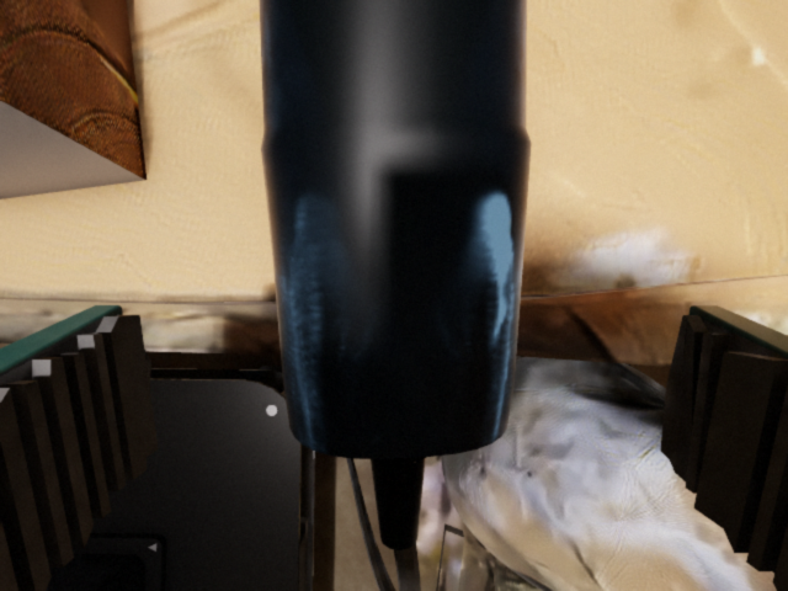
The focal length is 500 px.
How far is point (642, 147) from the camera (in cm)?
16.6
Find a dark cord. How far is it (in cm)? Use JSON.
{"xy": [381, 581], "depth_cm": 23.7}
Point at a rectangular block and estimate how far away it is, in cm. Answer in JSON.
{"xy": [79, 47], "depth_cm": 13.5}
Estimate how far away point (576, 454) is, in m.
0.572
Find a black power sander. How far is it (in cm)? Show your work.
Location: (415, 277)
Edge pixels: (274, 276), (521, 272)
Size in the image = √((521 − 274)² + (276 − 272)²) = 247 px
Real size ≈ 5.3 cm
Depth = focal length × real size ÷ size in the image = 500 × 5.3 ÷ 247 = 10.7 cm
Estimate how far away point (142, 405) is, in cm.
7.6
